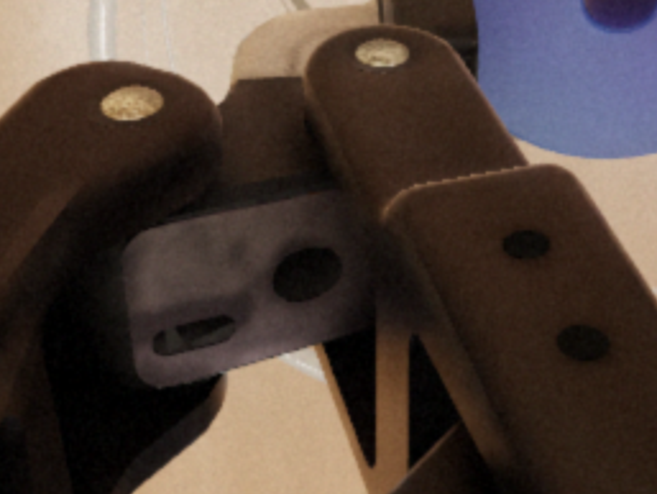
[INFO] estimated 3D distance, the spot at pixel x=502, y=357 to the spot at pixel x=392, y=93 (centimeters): 3.3
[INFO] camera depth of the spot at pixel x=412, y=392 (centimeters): 9.8
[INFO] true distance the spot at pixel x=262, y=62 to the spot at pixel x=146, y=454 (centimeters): 3.2
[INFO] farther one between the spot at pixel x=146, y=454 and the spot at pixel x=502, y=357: spot at pixel x=146, y=454
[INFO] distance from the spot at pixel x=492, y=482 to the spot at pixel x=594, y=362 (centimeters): 0.9
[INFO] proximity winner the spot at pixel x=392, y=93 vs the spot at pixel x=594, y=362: spot at pixel x=594, y=362
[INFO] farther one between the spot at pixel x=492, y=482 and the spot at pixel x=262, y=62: spot at pixel x=262, y=62
